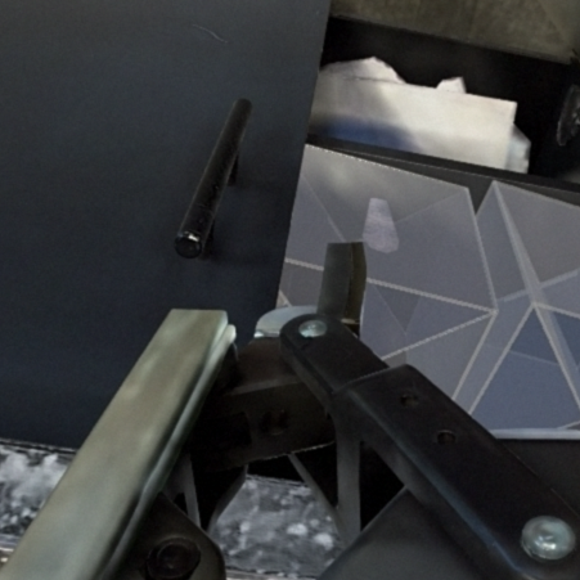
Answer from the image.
Q: What distance separates the spot at pixel (360, 301) from the camera in inches? Reply in plain English.
A: About 5 in.
Q: I'd like the distance from the camera to the spot at pixel (570, 494). Use inches. Reply in plain English.
A: The depth is 3 in.
Q: Say the depth of the spot at pixel (35, 161). Use inches. Reply in plain English.
A: About 15 in.
Q: I need to know which is nearer the camera, the spot at pixel (309, 553) or the spot at pixel (136, 575). Reply in plain English.
A: The spot at pixel (136, 575) sits closer.
Q: Which sits further from the lens, the spot at pixel (383, 407) or the spot at pixel (140, 270)? Reply in plain English.
A: Farther: the spot at pixel (140, 270)
Q: Find the real distance, not the image one, between the spot at pixel (35, 161) and the spot at pixel (383, 407). Use inches. Reply in plain English.
A: Around 13 in.
